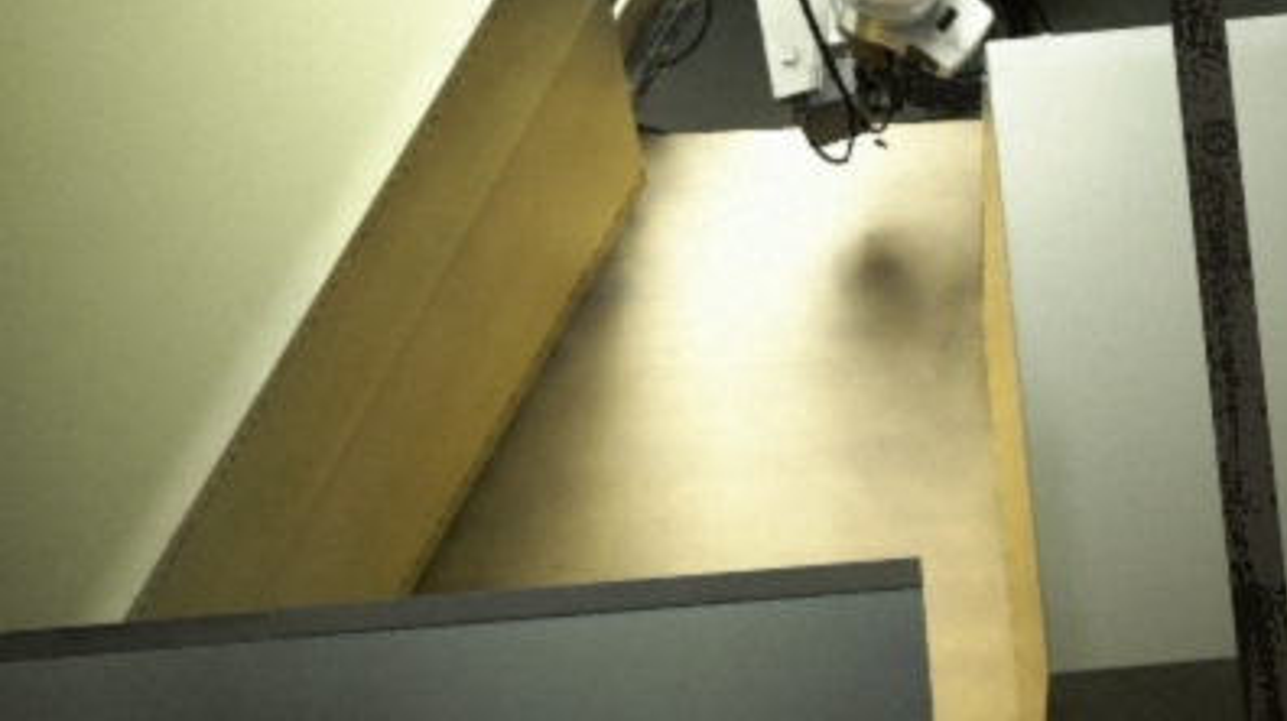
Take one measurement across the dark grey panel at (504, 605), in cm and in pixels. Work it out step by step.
True size ≈ 37.5 cm
Opposite edges: (279, 623), (922, 572)
Size in pixels = √((922 - 279)² + (623 - 572)²) = 645 px
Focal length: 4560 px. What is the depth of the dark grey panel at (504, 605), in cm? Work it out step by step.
Distance from the camera = focal length · true size / size in pixels = 4560 · 37.5 / 645 = 265.1 cm
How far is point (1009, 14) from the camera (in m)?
5.001
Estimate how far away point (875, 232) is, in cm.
399.1
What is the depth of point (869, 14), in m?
3.564
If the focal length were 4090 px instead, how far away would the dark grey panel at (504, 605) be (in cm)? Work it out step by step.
Distance from the camera = focal length · true size / size in pixels = 4090 · 37.5 / 645 = 237.8 cm
